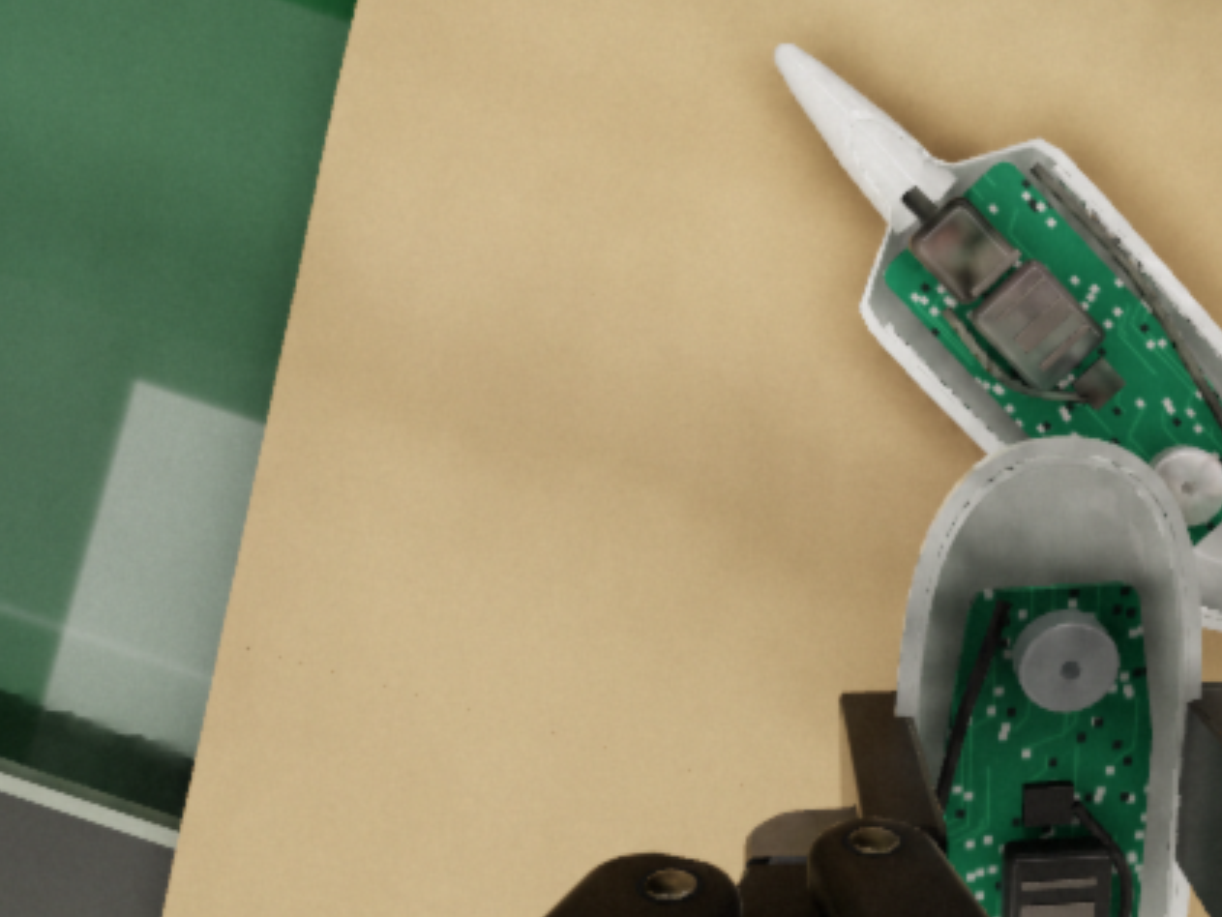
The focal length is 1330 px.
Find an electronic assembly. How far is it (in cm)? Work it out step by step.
Position in the image: (1084, 349)
Endpoints: (949, 412), (1136, 232)
Apparent span = √((1136 − 949)² + (412 − 232)²) = 260 px
Physical span ≈ 3.8 cm
Depth = focal length × physical span / apparent span = 1330 × 3.8 / 260 = 19.4 cm
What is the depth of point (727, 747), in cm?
21.7
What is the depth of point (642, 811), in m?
0.219
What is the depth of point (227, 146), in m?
0.228
